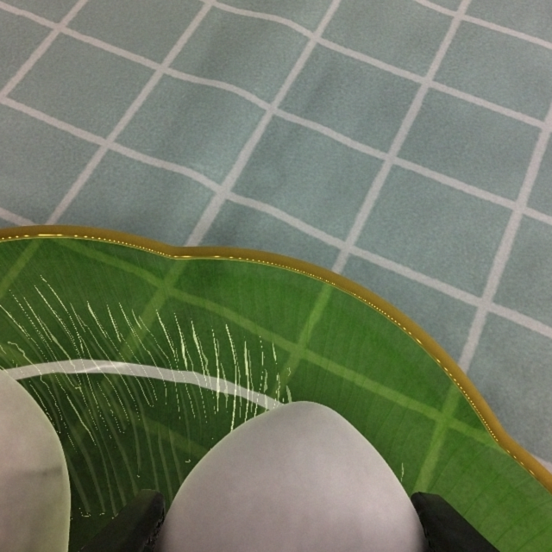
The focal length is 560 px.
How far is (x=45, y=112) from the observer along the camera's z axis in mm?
209

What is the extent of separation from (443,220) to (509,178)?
0.031 m

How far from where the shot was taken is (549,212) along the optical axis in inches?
7.57

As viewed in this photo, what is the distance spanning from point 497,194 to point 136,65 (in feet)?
0.473

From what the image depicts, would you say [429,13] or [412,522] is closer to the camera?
[412,522]

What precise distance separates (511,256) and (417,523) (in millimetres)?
116

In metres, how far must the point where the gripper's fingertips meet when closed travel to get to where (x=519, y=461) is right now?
0.055

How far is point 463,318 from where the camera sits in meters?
0.178

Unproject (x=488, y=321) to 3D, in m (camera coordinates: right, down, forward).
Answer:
(0.068, 0.014, 0.177)

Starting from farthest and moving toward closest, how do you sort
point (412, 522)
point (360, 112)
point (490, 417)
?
point (360, 112), point (490, 417), point (412, 522)

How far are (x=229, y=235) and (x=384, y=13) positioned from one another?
0.119 metres

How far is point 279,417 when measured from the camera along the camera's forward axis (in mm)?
105

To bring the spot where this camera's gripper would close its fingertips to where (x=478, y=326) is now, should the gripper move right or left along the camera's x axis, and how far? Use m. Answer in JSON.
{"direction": "right", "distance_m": 0.062}

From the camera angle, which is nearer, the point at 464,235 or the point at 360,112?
the point at 464,235

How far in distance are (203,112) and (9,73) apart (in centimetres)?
7.9

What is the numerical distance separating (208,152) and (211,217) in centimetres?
2.7

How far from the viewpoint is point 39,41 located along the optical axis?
0.223 meters

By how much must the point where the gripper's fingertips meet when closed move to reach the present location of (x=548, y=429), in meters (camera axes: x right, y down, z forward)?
(0.078, -0.006, 0.053)

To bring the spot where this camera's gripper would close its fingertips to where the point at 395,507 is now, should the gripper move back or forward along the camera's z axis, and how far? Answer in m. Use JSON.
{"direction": "back", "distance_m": 0.018}

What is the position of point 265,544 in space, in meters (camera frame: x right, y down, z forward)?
(-0.002, 0.040, 0.082)

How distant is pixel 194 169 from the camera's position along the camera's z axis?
198 mm

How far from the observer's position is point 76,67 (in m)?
0.217

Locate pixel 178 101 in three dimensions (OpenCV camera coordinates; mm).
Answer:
(-37, -66, 211)

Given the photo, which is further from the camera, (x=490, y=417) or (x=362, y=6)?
(x=362, y=6)

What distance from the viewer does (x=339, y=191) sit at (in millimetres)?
196

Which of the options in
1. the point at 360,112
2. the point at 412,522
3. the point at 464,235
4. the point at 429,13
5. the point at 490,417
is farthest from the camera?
the point at 429,13

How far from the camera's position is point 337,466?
0.094 m
